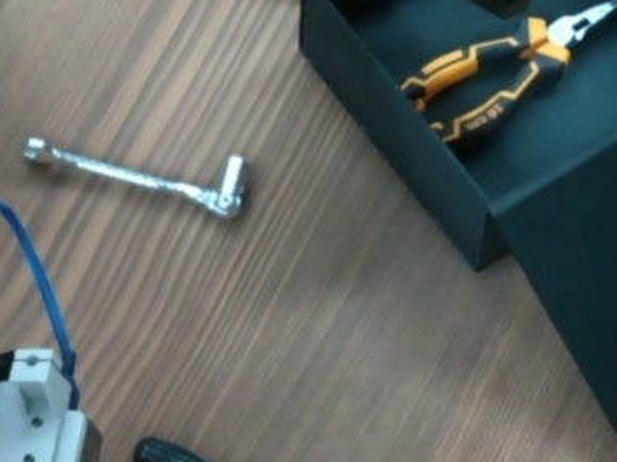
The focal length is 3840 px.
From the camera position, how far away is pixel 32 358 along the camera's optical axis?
1.869 metres

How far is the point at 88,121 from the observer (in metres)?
2.204

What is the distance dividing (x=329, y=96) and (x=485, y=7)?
0.151 meters

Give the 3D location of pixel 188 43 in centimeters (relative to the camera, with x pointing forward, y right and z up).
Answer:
(223.0, -7.0, 10.9)

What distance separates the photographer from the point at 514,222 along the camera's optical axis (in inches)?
82.73

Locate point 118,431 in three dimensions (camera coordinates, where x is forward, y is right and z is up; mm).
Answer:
(2117, -105, -111)

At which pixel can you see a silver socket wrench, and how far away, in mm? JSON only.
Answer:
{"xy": [234, 182], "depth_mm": 2172}

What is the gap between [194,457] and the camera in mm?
2091

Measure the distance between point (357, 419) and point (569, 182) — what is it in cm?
17.6

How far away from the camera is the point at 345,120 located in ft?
7.257

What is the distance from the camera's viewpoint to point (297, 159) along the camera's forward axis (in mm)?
2199

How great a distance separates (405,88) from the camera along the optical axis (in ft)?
7.209

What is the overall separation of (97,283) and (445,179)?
0.204 m

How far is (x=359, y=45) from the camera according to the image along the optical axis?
7.039 feet

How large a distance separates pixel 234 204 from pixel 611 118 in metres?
0.227
